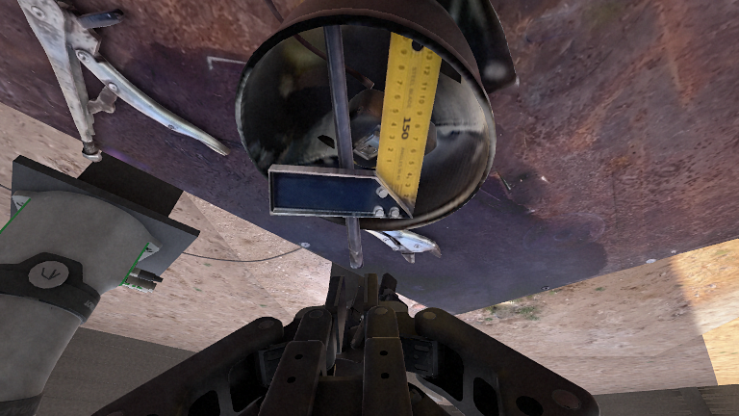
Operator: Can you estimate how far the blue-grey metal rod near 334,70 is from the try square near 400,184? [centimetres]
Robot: Roughly 10.1 centimetres.
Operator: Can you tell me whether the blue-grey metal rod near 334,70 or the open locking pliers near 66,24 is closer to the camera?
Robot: The blue-grey metal rod.
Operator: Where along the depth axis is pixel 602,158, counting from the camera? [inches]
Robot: Roughly 13.7 inches.
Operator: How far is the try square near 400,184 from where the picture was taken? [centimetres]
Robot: Roughly 25.1 centimetres.
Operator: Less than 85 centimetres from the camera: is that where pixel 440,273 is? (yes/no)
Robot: Yes.
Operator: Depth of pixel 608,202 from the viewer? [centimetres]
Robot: Roughly 40.6 centimetres.
